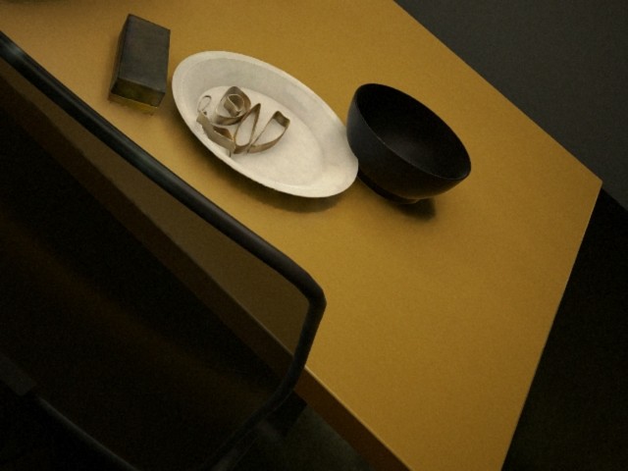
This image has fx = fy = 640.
If I'm looking through this camera, how far away is the curled brown strips @ (237, 150), in centimetres? No need to be exact.
68
So how far away from us is the curled brown strip @ (237, 90) in this picture, in centimetres? No need to be exact.
75
Estimate the camera's range to the black bowl @ (390, 130). Use centimetres. No need to be exact.
86
Could you tell me how far apart the dark grey block @ (144, 37) and the curled brown strips @ (237, 150) really are, in centimetres? No need to be exact.
16
What distance separates the dark grey block @ (144, 37) from the camera, in centimetres? No need to be exact.
68
